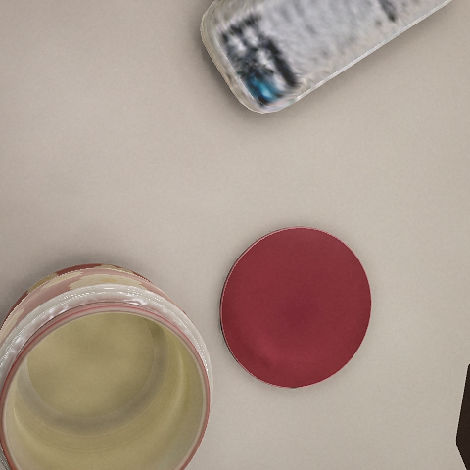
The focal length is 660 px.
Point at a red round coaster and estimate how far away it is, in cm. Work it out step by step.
Location: (301, 326)
Endpoints: (259, 379), (331, 235)
Span in the image = sqrt((331 - 259)^2 + (379 - 235)^2) = 161 px
True span: about 9.0 cm
Distance from the camera = focal length * true span / span in the image = 660 * 9.0 / 161 = 36.9 cm
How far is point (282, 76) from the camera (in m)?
0.33
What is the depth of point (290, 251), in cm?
36.4
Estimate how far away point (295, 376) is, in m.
0.37
